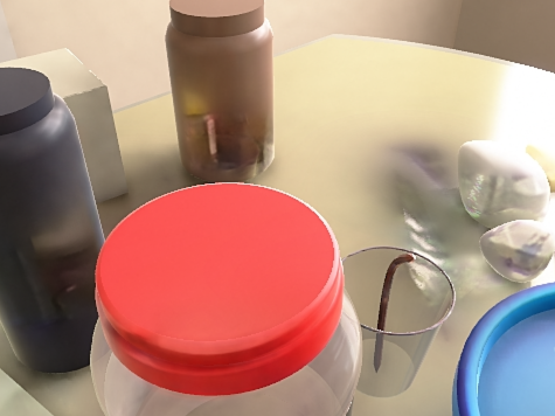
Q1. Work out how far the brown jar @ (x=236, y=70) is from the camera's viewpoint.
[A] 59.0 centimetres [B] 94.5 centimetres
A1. A

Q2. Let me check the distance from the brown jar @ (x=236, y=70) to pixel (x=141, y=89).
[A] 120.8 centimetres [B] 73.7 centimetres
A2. A

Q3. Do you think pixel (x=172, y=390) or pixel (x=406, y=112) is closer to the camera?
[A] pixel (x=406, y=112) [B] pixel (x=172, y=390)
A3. B

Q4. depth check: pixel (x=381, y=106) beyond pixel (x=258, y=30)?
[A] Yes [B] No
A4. A

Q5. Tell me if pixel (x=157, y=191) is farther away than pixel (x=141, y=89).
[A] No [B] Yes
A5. A

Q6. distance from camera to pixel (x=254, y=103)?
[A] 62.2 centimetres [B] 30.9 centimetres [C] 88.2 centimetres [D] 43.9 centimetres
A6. A

